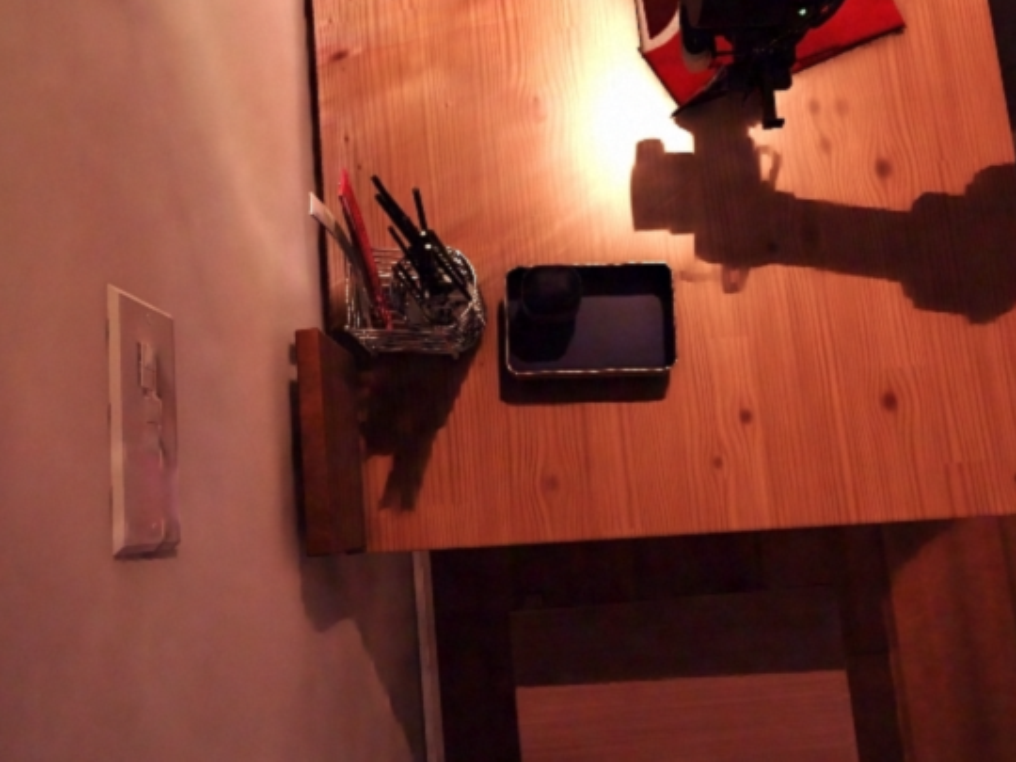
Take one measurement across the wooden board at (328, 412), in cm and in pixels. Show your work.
Real size ≈ 19.6 cm
Opposite edges: (323, 333), (337, 553)
Apparent size = √((337 − 323)² + (553 − 333)²) = 220 px
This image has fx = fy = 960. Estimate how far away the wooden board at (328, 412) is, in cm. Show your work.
Distance from the camera = focal length × real size ÷ apparent size = 960 × 19.6 ÷ 220 = 85.5 cm
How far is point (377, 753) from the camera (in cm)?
115.8
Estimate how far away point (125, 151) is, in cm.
57.7
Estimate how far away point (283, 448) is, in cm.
86.6
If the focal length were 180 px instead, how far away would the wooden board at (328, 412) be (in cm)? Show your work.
Distance from the camera = focal length × real size ÷ apparent size = 180 × 19.6 ÷ 220 = 16.0 cm
